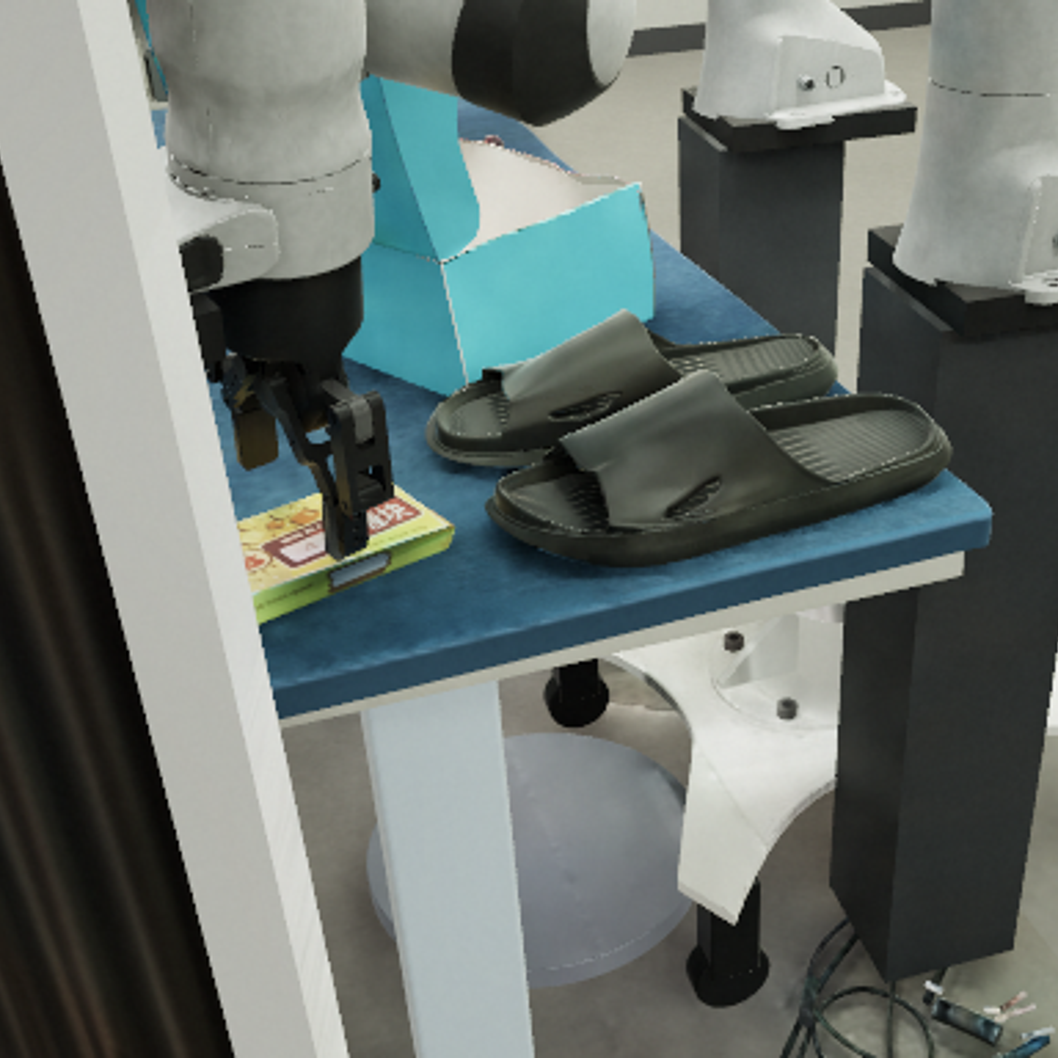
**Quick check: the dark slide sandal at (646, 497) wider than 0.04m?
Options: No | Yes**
Yes

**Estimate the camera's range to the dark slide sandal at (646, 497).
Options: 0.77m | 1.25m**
0.77m

